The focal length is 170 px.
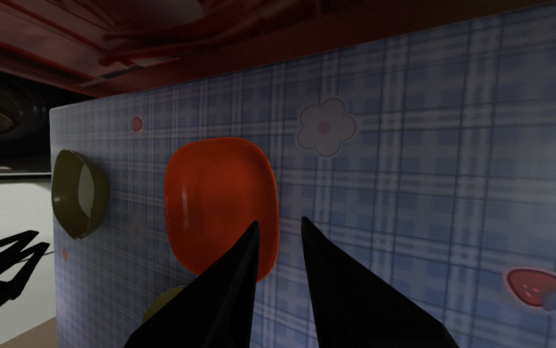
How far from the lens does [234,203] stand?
192 millimetres

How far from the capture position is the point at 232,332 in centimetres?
7.7

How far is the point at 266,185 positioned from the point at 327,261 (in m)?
0.122

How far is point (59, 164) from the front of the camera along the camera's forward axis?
0.308 metres

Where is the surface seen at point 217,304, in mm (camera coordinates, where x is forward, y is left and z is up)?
(47, 17, -37)

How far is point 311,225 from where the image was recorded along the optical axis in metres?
0.092

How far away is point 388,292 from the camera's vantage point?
0.046 m

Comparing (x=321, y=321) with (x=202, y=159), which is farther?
(x=202, y=159)

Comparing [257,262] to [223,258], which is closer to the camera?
[223,258]

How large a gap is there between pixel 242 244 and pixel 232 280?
0.075 feet

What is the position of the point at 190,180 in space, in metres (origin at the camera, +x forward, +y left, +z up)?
(0.212, 0.112, -0.008)

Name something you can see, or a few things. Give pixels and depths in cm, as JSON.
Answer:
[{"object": "green square dish", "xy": [72, 195], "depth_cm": 33.2}]

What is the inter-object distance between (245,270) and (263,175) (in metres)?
0.113

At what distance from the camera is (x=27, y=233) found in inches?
10.46

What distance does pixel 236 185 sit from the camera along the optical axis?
191mm

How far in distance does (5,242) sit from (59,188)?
0.345 feet

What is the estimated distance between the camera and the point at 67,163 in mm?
314

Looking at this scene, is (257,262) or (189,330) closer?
(189,330)
